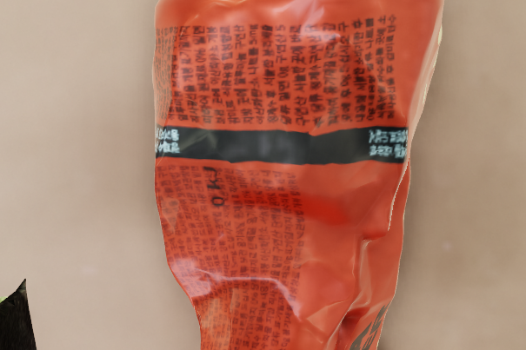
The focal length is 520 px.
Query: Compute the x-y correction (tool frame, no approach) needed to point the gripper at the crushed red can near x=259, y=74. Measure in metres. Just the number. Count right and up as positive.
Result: -0.011, 0.038
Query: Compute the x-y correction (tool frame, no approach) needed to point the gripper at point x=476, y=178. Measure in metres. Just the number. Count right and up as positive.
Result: 0.046, 0.006
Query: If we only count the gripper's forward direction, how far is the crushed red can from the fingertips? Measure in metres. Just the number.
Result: 0.007
